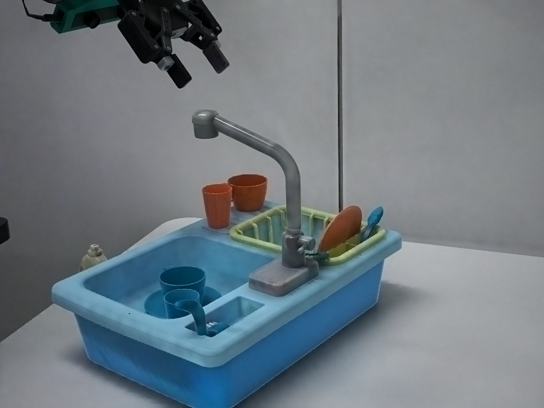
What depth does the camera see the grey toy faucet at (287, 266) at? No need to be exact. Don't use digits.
ninety-three centimetres

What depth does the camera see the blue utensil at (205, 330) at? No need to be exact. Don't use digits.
eighty-one centimetres

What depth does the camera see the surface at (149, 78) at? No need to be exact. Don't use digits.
one hundred thirty-six centimetres

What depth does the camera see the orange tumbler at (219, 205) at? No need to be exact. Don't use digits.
one hundred seven centimetres

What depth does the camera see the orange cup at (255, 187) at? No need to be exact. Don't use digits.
one hundred twelve centimetres

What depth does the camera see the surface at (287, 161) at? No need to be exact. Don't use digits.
eighty-nine centimetres

